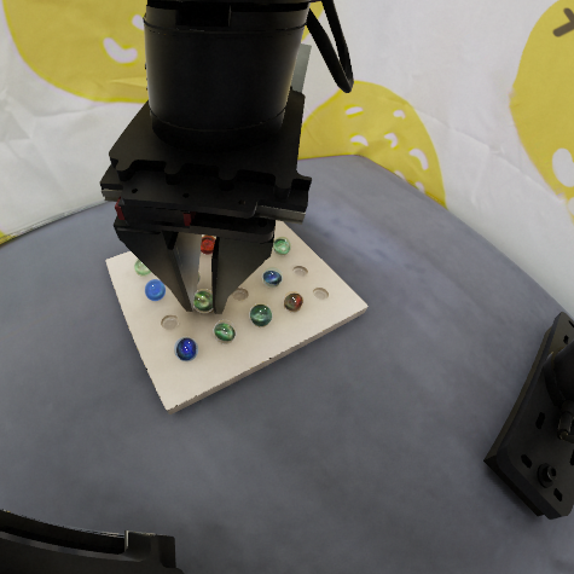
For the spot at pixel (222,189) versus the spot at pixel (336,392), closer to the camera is the spot at pixel (222,189).
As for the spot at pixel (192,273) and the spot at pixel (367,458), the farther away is the spot at pixel (192,273).
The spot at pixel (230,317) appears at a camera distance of 18.9 cm.
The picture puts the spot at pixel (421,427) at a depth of 16.2 cm.
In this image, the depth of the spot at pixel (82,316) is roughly 17.8 cm.
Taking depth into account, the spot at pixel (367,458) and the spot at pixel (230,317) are 11.3 cm apart.
